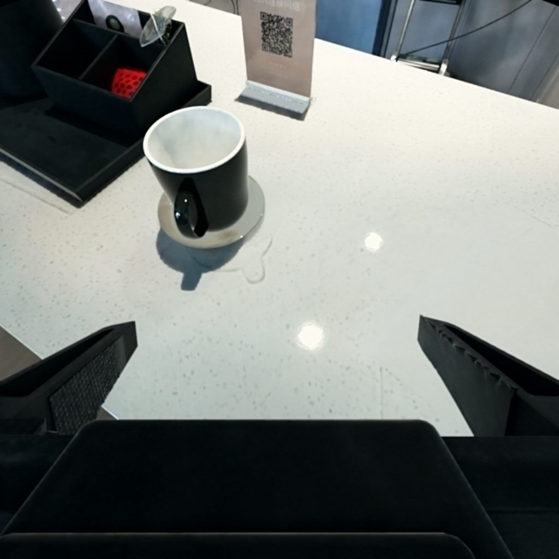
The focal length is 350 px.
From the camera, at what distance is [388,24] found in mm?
1548

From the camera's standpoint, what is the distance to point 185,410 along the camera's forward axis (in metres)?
0.28

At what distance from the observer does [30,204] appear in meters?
0.40

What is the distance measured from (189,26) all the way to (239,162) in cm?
46.4

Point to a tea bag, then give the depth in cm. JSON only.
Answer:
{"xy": [152, 31], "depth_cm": 40.4}

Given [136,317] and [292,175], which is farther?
[292,175]

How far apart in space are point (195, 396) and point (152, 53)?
0.41 metres

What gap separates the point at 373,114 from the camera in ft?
1.54

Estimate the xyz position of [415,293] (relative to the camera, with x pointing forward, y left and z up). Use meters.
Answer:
(0.334, -0.129, -0.013)

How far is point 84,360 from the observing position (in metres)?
0.09

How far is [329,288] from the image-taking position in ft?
1.11

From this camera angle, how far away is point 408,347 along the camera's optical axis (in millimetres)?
308

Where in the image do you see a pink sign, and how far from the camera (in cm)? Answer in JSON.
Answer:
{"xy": [273, 64], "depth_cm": 46.1}

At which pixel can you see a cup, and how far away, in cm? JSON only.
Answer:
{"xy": [201, 187], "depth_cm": 29.6}

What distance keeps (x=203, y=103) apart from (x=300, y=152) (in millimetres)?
162

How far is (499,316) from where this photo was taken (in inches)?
12.61

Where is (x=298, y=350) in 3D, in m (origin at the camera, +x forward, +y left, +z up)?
(0.308, -0.016, -0.062)

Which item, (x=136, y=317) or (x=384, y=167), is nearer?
(x=136, y=317)

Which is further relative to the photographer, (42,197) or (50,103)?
(50,103)

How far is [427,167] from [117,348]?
413 millimetres

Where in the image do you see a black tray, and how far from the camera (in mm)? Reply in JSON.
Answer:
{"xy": [60, 135], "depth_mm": 456}
